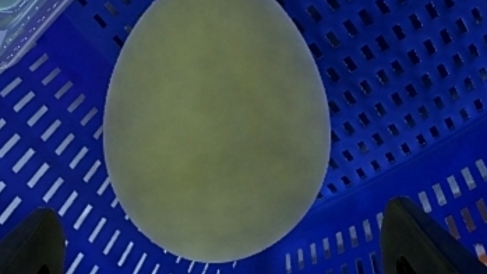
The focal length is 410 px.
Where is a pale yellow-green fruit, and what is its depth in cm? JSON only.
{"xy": [211, 133], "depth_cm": 9.0}
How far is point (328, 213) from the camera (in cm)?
18.3
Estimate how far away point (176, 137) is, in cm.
9.1
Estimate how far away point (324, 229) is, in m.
0.179
